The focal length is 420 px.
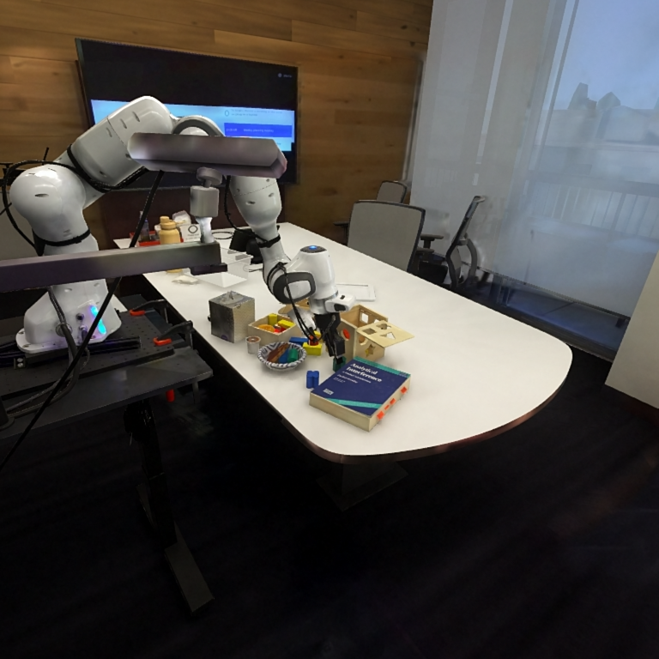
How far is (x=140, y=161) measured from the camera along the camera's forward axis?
46.1 cm

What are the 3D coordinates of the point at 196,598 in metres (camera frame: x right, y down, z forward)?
(-0.418, 0.842, 1.308)

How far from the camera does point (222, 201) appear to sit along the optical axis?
2.851m

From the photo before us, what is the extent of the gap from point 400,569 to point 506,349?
2.870ft

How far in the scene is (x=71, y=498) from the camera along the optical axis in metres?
1.731

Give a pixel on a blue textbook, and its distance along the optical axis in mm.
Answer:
(363, 380), 1164 mm

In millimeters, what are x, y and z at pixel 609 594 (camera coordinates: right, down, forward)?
(975, 921, 1454)

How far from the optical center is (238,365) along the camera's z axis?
129.7 centimetres

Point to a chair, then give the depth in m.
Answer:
(423, 271), 3.038 m

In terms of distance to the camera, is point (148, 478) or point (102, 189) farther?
point (148, 478)

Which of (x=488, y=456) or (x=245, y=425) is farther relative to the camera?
(x=245, y=425)

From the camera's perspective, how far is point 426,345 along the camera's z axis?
1.461 meters

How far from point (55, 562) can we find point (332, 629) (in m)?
1.003

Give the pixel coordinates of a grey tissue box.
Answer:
(240,307)

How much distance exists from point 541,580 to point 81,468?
1930 mm

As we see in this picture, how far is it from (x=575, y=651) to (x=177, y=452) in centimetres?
169.2

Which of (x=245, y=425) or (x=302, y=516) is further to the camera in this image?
(x=245, y=425)

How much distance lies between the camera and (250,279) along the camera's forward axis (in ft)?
6.582

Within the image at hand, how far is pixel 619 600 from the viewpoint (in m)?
1.436

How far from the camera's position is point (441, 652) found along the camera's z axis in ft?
4.176
